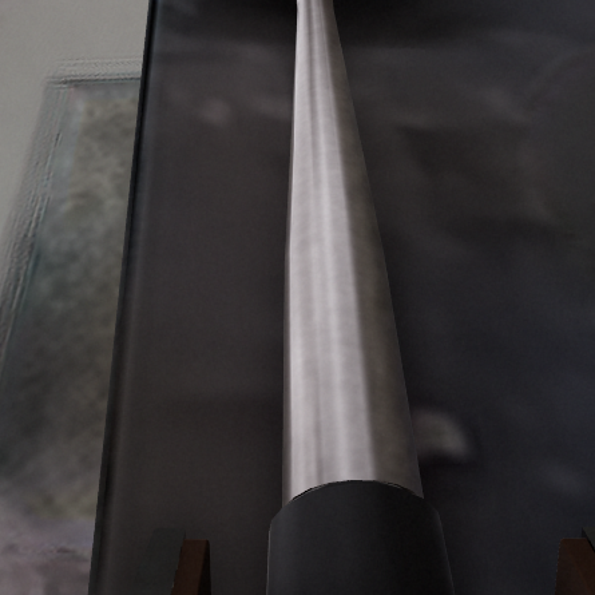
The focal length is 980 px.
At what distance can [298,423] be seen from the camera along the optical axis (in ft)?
0.454

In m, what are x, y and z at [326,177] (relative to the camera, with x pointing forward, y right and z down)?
(0.184, 0.005, -0.022)

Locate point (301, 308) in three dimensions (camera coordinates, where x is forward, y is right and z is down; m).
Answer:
(0.157, 0.001, 0.002)

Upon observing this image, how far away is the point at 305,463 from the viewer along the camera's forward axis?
0.132 meters

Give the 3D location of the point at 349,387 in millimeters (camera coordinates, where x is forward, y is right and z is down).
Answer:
(140, 7, 13)

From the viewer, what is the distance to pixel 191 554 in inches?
4.46

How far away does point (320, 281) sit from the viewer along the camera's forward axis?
0.160 meters

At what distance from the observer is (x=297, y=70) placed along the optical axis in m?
0.224

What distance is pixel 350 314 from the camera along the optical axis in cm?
15.3

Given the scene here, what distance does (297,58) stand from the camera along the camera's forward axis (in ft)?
0.752

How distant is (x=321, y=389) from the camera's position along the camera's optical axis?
14.1 centimetres

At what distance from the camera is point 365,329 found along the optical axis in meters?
0.151
